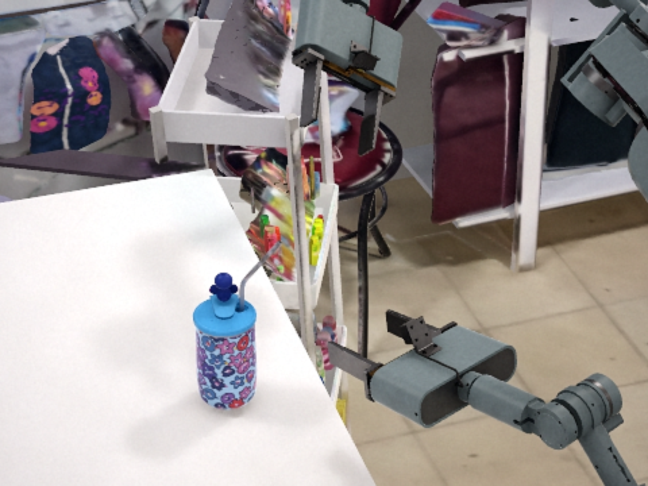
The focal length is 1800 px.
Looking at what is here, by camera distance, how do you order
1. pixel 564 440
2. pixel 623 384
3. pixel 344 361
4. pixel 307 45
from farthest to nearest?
pixel 623 384
pixel 307 45
pixel 344 361
pixel 564 440

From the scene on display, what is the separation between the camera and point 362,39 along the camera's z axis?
7.871 ft

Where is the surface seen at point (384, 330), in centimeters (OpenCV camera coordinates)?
(13.9, 20.2, 417.8)

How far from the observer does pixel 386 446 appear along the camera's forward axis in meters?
3.819

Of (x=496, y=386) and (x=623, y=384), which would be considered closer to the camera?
(x=496, y=386)

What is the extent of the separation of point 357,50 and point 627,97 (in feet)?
1.615

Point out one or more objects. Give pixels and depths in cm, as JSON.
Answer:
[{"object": "light blue lid", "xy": [218, 323], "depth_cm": 222.6}, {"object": "blue printed tumbler", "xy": [234, 377], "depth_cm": 224.9}]

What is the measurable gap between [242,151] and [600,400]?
2.061 metres

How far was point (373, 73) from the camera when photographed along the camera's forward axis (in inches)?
94.21

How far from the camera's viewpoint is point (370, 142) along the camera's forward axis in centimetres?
236.3

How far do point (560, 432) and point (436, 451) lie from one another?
186.8 cm

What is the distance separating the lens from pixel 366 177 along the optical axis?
387.5cm

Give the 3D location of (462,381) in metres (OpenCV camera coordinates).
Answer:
(0.157, 0.157, 2.048)

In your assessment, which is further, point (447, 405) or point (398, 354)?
point (398, 354)

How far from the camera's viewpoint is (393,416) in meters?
3.905

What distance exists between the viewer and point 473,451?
149.75 inches

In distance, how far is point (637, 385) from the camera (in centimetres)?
399.8

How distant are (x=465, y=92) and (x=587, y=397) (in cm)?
220.8
